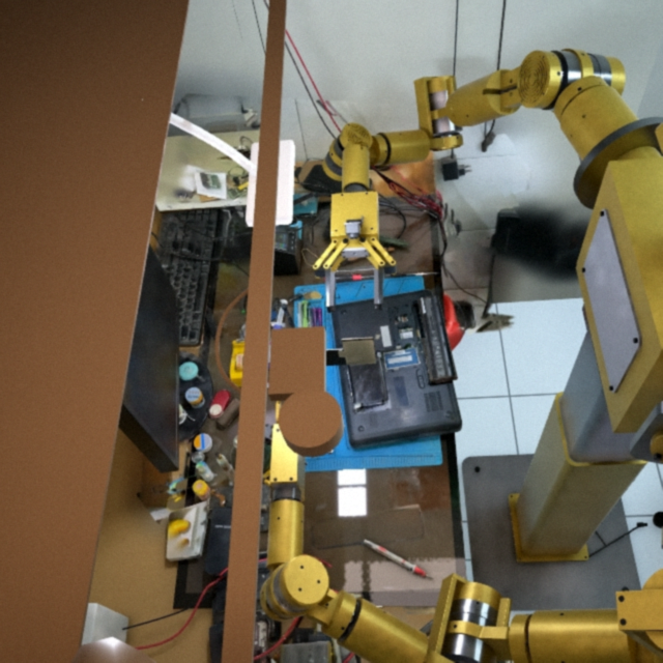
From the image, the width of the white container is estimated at 8 cm.
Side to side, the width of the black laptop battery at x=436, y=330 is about 6 cm.
